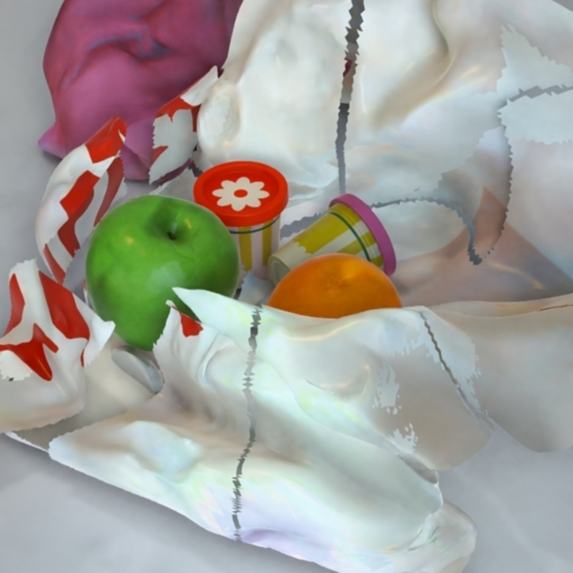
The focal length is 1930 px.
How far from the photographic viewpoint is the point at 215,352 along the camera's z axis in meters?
0.908

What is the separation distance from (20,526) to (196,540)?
3.45 inches

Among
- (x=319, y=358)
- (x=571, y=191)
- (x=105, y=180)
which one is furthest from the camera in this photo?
(x=105, y=180)

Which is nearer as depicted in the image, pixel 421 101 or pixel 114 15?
pixel 421 101

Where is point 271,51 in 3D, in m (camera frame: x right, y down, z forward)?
(-0.008, -0.132, 1.087)

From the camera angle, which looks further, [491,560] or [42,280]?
[42,280]

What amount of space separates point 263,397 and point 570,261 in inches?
9.01

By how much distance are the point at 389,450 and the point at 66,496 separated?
0.612 ft

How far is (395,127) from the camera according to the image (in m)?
1.027

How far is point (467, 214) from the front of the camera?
44.34 inches

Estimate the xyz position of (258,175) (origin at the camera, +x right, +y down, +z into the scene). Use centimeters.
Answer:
(-1.5, -6.1, 106.4)

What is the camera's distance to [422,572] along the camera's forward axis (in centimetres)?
88.8

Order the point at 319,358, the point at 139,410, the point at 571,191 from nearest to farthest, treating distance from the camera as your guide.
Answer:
the point at 319,358 → the point at 139,410 → the point at 571,191

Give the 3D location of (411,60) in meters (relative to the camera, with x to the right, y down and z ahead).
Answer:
(0.069, -0.125, 1.062)

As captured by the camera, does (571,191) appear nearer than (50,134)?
Yes

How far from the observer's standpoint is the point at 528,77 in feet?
3.323

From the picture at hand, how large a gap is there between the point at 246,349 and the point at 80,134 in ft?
1.003

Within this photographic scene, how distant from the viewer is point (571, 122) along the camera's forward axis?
1.020m

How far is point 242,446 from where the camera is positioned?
0.907 metres

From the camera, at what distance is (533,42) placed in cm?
103.1

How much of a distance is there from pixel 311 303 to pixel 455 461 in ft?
0.466

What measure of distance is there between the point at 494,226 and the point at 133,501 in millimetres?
262

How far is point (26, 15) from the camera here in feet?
4.317
